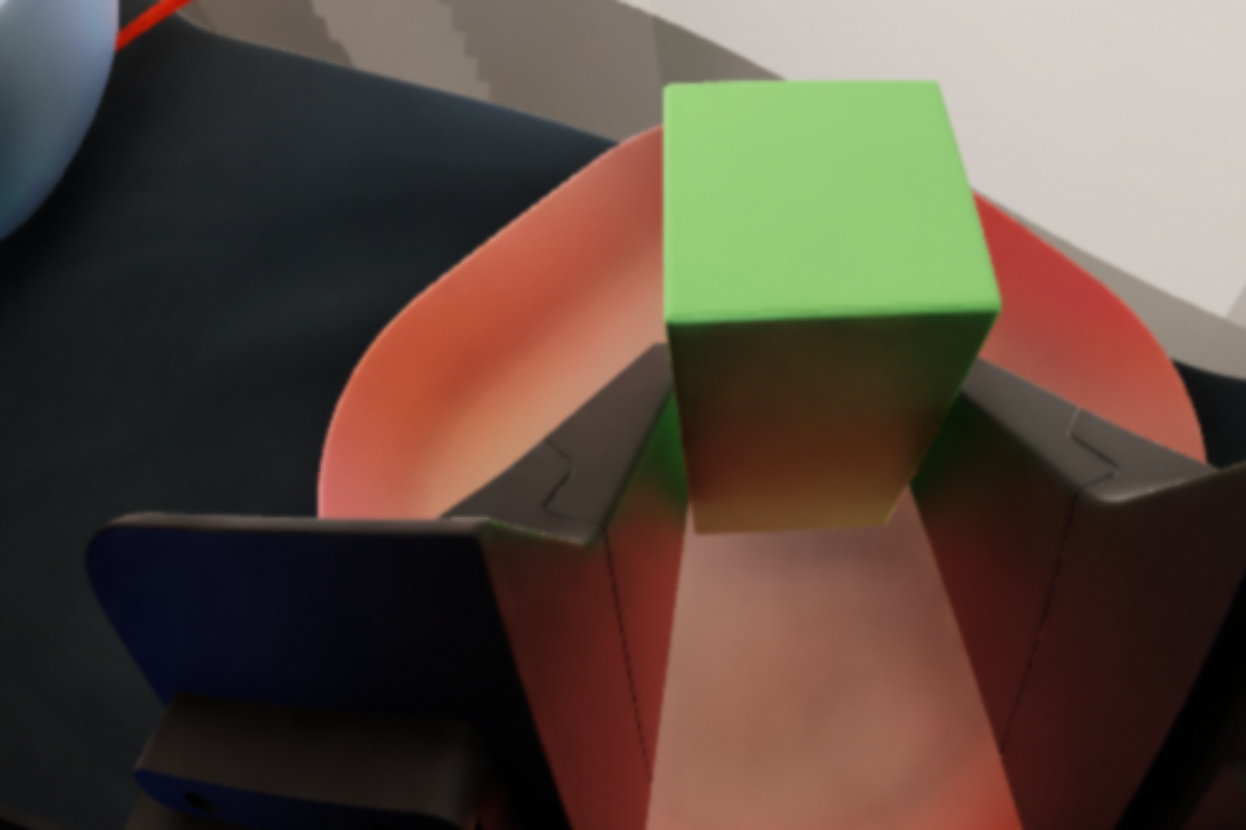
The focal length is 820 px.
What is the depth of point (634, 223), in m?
0.167
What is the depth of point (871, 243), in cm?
6.9
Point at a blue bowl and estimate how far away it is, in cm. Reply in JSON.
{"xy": [3, 94], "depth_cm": 13.9}
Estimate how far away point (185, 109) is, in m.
0.209
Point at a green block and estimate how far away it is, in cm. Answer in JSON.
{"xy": [805, 301], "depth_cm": 6.7}
